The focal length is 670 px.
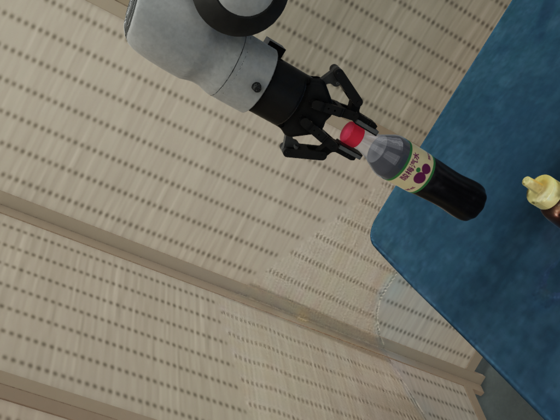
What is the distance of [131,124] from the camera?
1418 millimetres

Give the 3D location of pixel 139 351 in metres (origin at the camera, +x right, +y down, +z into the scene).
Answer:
(-0.265, 0.266, 1.264)

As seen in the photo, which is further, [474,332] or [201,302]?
[201,302]

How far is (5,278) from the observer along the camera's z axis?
3.988 feet

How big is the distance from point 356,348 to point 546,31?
2.961 ft

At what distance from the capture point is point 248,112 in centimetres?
149.4

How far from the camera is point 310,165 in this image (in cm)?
157.8

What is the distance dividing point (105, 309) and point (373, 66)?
0.802 metres

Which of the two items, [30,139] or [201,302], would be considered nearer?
[30,139]

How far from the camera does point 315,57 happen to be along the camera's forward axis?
4.930 feet

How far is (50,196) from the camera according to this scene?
140.0cm

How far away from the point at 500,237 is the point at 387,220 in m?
0.324

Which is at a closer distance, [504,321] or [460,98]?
[504,321]

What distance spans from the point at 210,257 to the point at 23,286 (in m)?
0.453

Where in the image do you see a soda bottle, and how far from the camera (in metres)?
[443, 182], 0.923 metres

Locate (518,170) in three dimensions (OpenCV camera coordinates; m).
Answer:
(0.384, -0.063, 1.080)

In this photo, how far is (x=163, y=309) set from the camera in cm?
140.6

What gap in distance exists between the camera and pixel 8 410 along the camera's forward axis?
0.991m
